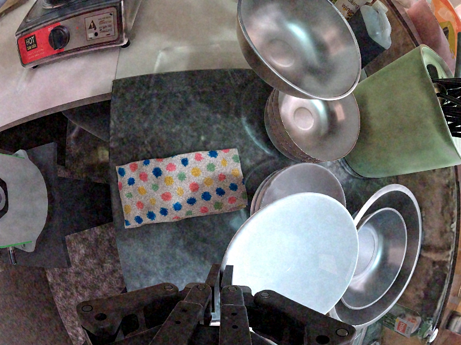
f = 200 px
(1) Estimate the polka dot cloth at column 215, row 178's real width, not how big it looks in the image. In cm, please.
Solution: Best guess: 9.9 cm.
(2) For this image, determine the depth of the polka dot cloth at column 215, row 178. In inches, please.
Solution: 12.3 in or so.
